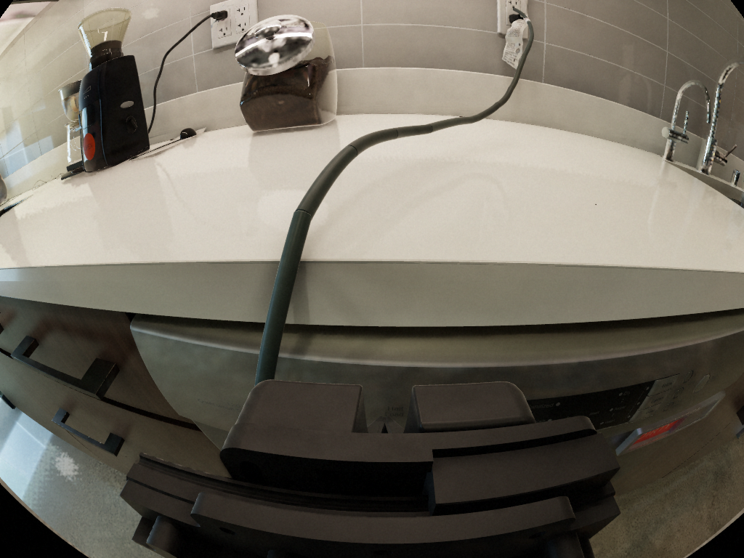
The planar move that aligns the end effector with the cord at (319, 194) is 29 mm to the left and 111 mm up.
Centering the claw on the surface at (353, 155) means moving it 17 mm to the left and 126 mm up.
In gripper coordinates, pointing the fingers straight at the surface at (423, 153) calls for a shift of 35 mm to the right and 124 mm up.
